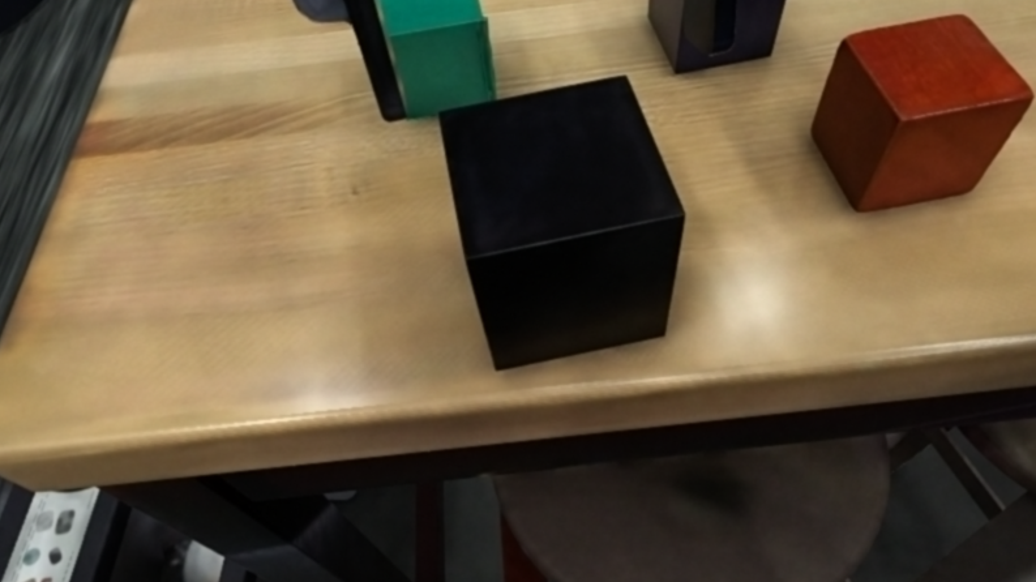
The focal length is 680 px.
- Is the black block @ 549,290 more than 30 millimetres in width?
1) No 2) Yes
- 2)
- Let me check the distance from the black block @ 549,290 to the orange block @ 881,102.
1) 143 millimetres 2) 220 millimetres
- 1)
- Roughly how long would you say the black block @ 549,290 is?
1) 49 millimetres 2) 92 millimetres
- 2)
